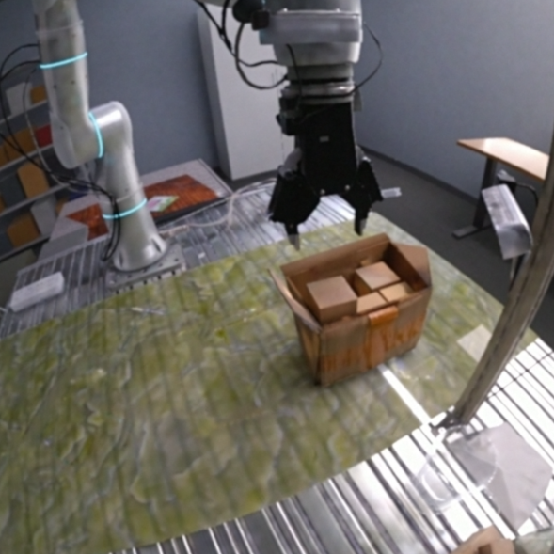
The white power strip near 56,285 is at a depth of 79 cm.
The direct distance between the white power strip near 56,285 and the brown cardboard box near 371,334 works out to 83 cm.
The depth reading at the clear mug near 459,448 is 33 cm.
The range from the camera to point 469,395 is 38 cm.
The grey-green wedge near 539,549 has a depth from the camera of 22 cm.
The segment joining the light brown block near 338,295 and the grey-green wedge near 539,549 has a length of 48 cm.
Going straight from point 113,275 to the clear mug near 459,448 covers 87 cm.
